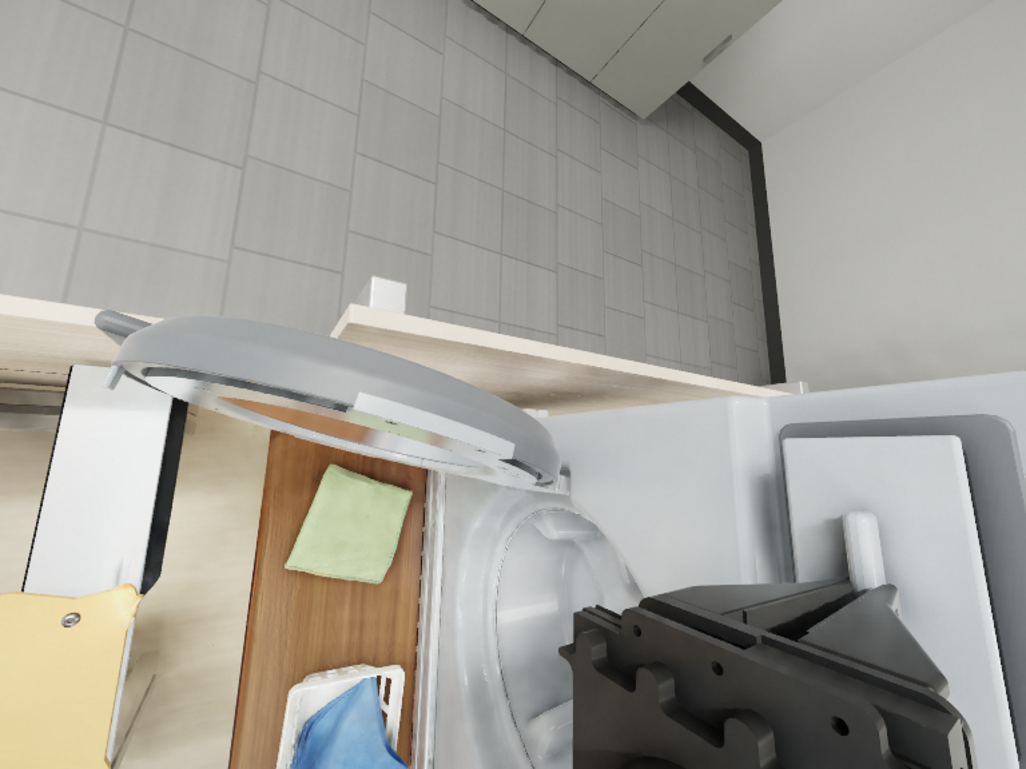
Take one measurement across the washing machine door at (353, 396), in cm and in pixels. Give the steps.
Actual size ~ 21.7 cm
Endpoints: (103, 333), (558, 449)
Size in pixels = sqrt((558 - 103)**2 + (449 - 333)**2) = 470 px
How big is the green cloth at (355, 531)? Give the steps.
Actual size ~ 10.2 cm
Endpoints: (307, 515), (396, 545)
Size in pixels = sqrt((396 - 307)**2 + (545 - 515)**2) = 94 px
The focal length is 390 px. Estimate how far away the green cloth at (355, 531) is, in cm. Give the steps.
Depth = focal length * actual size / size in pixels = 390 * 10.2 / 94 = 42.3 cm
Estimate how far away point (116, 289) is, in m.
1.00
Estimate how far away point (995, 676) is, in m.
0.11
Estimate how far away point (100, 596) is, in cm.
26.0
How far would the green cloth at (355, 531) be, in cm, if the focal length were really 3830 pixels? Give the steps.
Depth = focal length * actual size / size in pixels = 3830 * 10.2 / 94 = 415.6 cm
